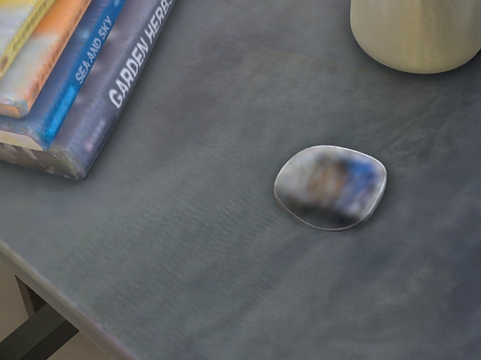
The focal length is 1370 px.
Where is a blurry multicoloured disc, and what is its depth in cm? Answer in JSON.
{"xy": [305, 183], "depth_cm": 83.0}
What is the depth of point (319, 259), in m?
0.800
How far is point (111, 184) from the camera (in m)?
0.849
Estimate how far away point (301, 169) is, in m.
0.836
